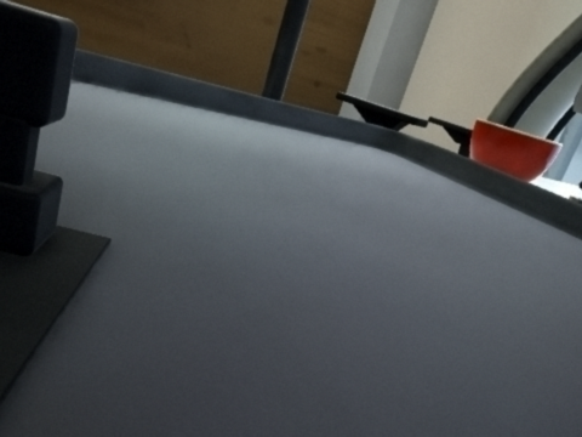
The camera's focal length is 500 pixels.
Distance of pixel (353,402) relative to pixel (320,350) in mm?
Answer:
17 mm
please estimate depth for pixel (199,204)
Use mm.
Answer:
186 mm
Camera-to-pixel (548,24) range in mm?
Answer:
1760 mm
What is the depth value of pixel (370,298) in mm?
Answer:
152 mm
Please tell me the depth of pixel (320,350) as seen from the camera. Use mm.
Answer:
115 mm
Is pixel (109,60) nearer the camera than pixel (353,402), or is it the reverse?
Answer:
Pixel (353,402)
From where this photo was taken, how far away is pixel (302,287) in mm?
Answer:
144 mm
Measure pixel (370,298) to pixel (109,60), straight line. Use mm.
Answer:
316 mm
